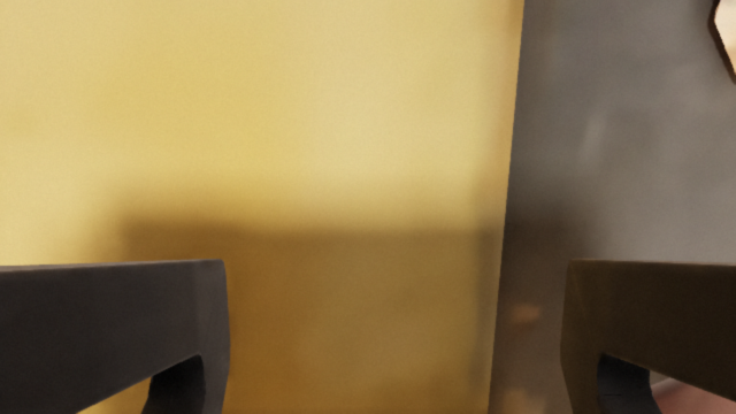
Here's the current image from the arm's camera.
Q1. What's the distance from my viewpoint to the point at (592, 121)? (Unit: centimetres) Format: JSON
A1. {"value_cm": 16.7}

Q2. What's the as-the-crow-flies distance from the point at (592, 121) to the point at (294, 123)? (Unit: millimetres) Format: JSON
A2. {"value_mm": 74}

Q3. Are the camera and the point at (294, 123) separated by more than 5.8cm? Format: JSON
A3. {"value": true}

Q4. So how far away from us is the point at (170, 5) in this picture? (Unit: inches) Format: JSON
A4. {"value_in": 4.6}

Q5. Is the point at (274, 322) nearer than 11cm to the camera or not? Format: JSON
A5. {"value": false}

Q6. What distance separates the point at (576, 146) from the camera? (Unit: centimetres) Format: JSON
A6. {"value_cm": 16.8}

